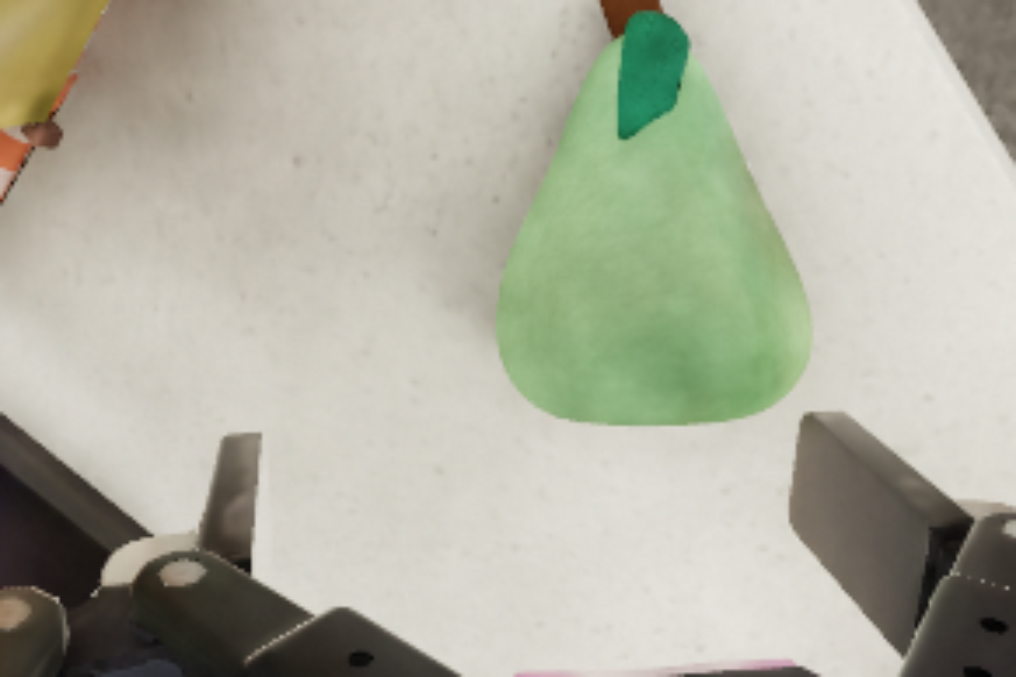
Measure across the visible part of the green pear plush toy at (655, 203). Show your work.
Real size ≈ 5.3 cm
Edges: (503, 273), (746, 162)
Size in the image = √((746 - 503)² + (273 - 162)²) = 267 px
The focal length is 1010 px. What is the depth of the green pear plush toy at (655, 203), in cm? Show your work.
Distance = focal length · real size / size in the image = 1010 · 5.3 / 267 = 20.0 cm
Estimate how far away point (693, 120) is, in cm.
19.8
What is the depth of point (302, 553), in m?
0.28
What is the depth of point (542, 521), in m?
0.27
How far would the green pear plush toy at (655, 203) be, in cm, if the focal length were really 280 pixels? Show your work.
Distance = focal length · real size / size in the image = 280 · 5.3 / 267 = 5.6 cm
